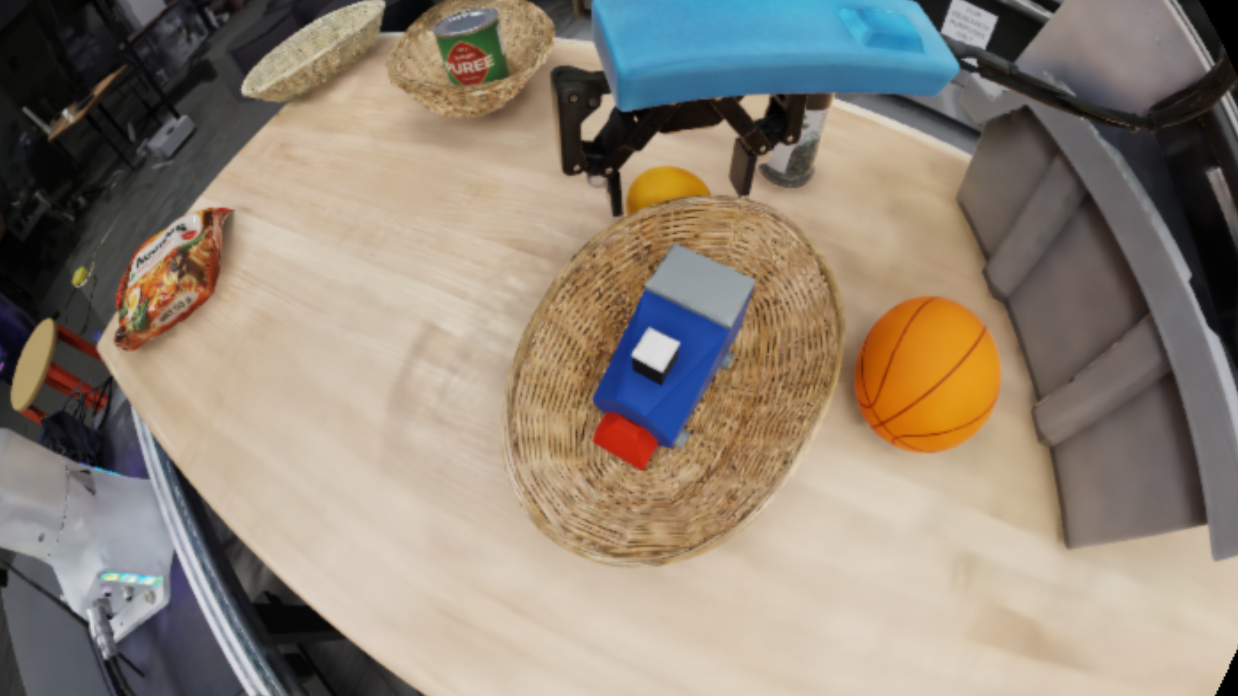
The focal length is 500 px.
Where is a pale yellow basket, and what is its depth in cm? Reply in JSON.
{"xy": [309, 73], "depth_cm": 49.8}
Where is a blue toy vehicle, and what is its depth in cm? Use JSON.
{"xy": [666, 318], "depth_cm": 24.2}
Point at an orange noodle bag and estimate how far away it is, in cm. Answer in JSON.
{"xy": [150, 290], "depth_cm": 35.6}
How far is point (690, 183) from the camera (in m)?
0.30
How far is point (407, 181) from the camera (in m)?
0.41
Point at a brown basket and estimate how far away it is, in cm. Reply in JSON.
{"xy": [757, 460], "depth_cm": 23.8}
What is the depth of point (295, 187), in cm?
43.9
